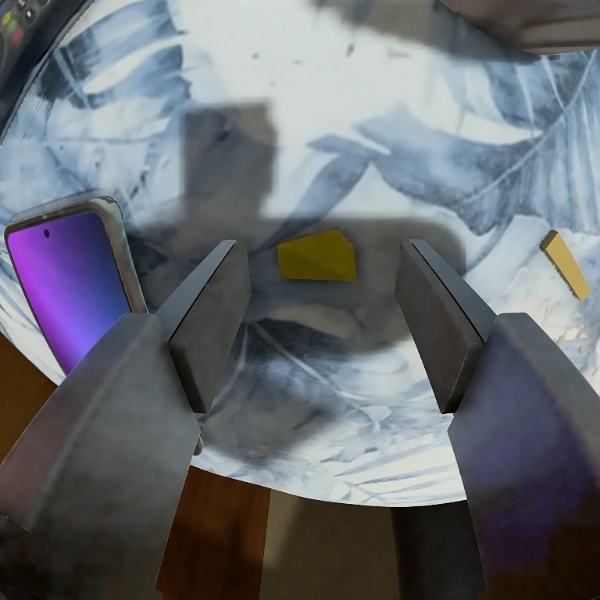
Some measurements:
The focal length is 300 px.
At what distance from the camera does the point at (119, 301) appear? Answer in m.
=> 0.106 metres
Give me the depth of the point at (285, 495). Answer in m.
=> 0.830 metres
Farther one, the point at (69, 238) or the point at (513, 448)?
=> the point at (69, 238)
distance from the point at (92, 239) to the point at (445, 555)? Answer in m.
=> 0.550 metres
